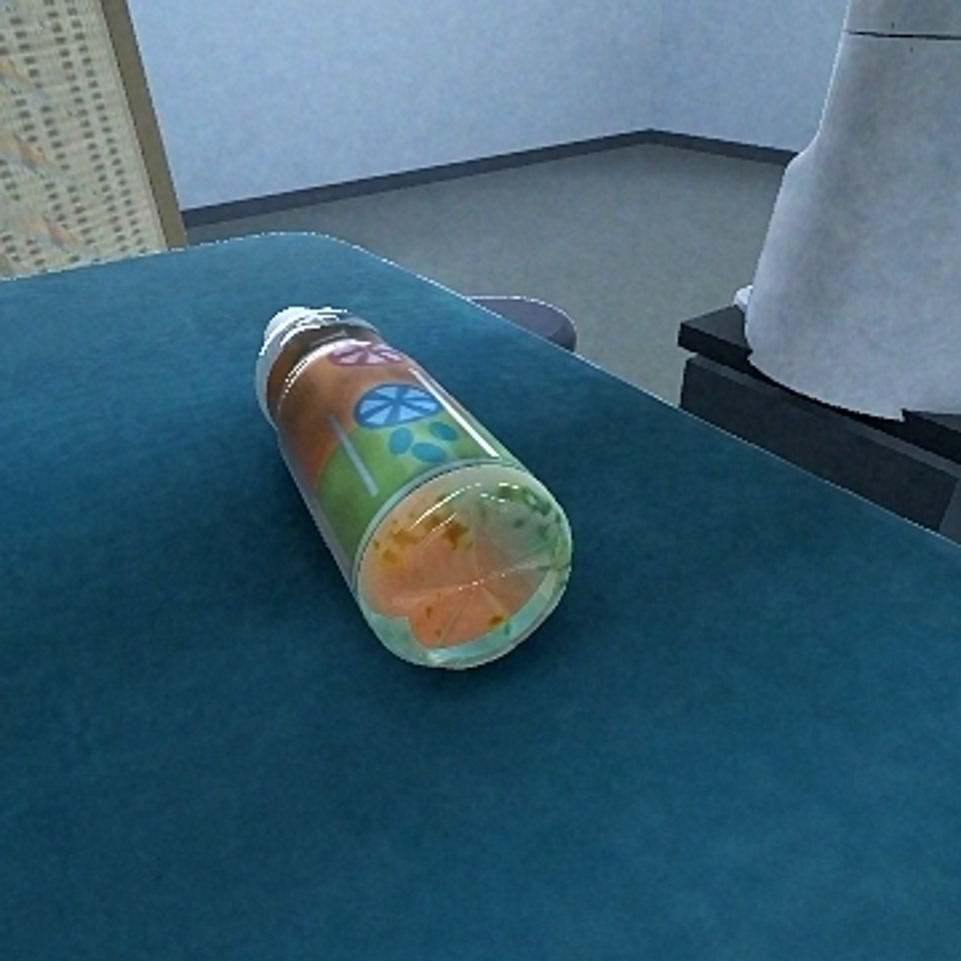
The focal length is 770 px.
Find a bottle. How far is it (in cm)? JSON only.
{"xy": [420, 484], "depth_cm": 19.4}
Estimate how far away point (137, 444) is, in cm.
34.0
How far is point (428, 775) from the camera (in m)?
0.195
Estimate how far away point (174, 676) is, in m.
0.225
